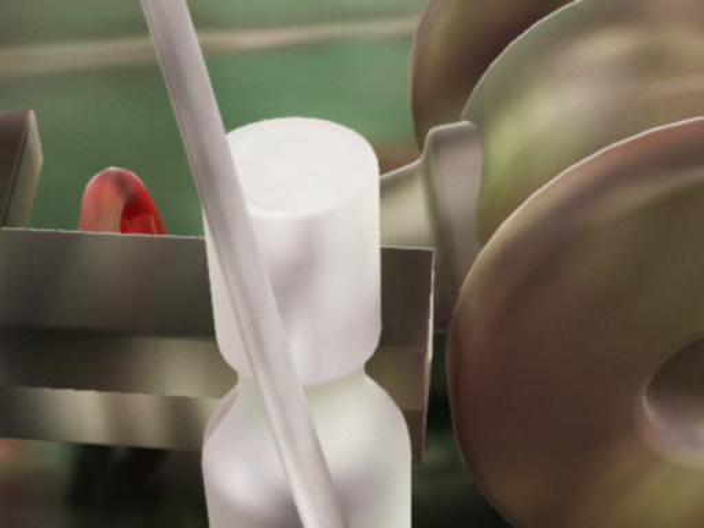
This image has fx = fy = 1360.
For this image, determine the depth of the white cable at pixel (311, 472).

24.7 cm

Tell me the distance from the camera to point (226, 47).

72.1 cm

Tell me how far into the scene point (245, 521) sits, measured from the camera.

32.5 cm

